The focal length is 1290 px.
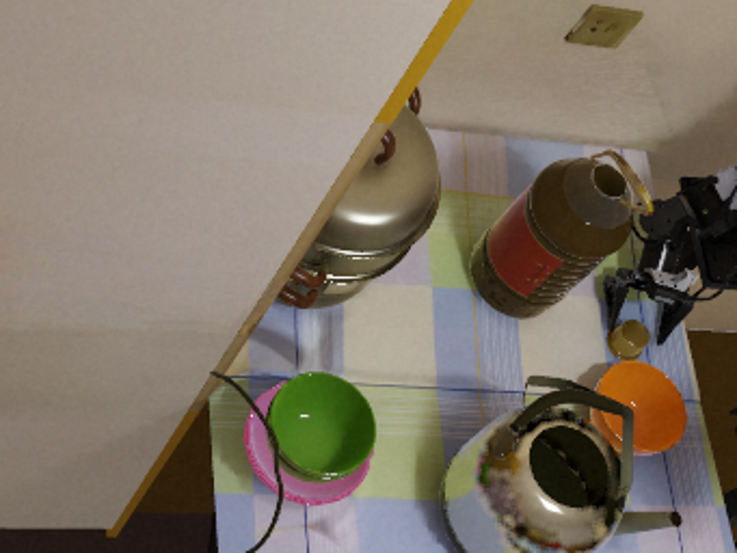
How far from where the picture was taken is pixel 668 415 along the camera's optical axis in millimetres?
2005

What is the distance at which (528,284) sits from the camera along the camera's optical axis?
1.938 metres

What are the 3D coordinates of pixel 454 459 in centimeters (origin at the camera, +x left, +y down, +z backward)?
(-12.3, 26.0, -183.6)

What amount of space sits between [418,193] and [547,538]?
1.596ft

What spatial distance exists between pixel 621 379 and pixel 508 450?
1.236 ft

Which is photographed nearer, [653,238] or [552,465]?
[552,465]

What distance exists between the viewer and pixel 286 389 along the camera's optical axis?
1.743m

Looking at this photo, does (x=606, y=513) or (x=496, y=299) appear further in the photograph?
(x=496, y=299)

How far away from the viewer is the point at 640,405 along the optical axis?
6.675 ft

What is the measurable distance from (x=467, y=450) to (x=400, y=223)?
33.4 centimetres

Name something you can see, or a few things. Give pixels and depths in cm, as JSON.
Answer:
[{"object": "green bowl", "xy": [316, 428], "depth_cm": 179.2}, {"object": "steel steamer tier", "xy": [316, 262], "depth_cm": 175.3}, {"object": "steel kettle", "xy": [558, 482], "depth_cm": 193.2}]

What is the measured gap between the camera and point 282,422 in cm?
177.1

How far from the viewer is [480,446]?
1.748 metres

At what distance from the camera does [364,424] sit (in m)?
1.764

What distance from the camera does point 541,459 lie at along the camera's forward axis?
76.22 inches

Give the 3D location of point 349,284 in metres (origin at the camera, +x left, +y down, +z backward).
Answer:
(0.027, 0.010, -1.788)

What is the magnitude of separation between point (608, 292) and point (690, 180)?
320 mm

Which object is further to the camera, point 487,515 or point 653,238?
point 653,238
